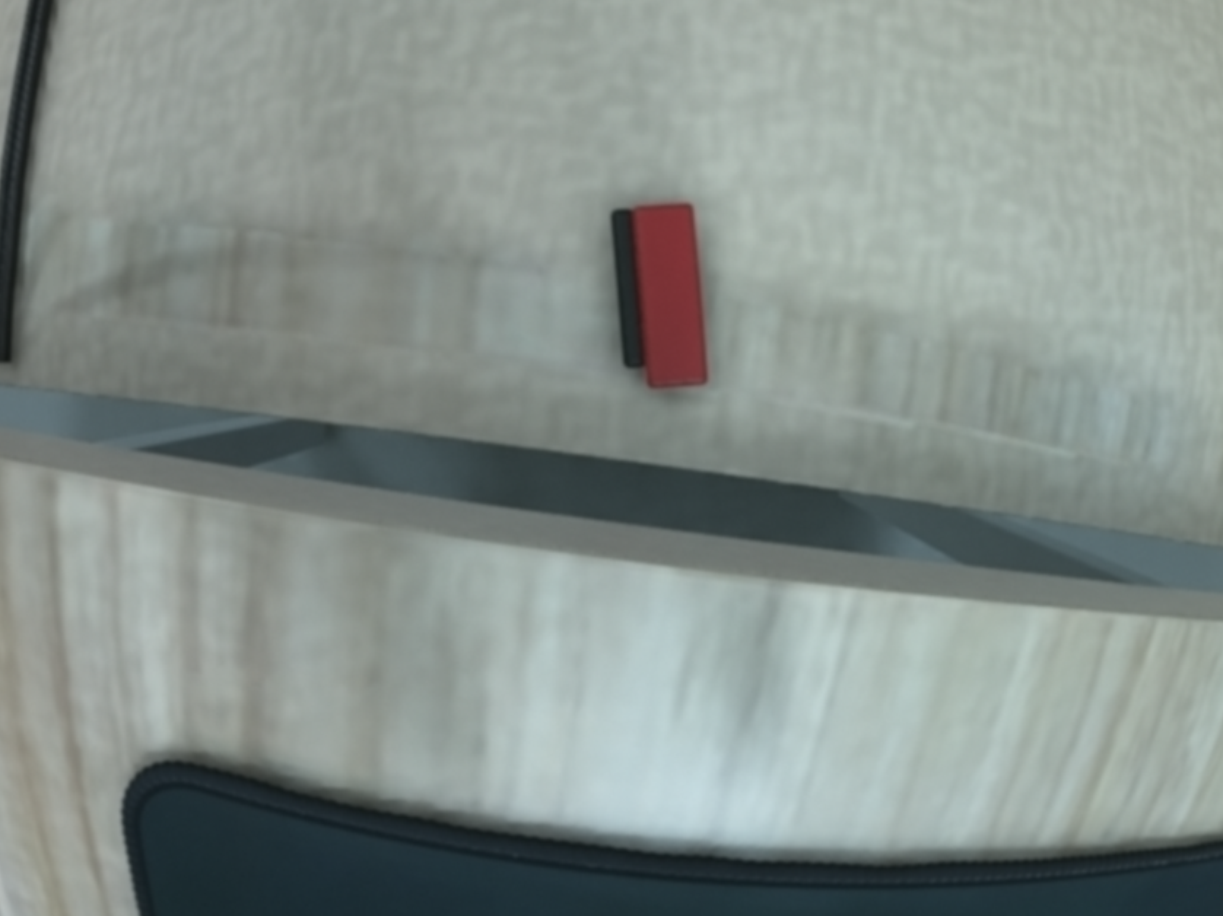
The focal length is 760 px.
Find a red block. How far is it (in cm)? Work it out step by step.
Pixel: (669, 346)
Edges: (651, 204), (666, 387)
Span in the image = sqrt((666 - 651)**2 + (387 - 204)**2) = 184 px
True span ~ 3.4 cm
Distance from the camera = focal length * true span / span in the image = 760 * 3.4 / 184 = 14.0 cm
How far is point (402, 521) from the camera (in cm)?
10.3
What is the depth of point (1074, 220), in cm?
13.7
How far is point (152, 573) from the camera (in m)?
0.10
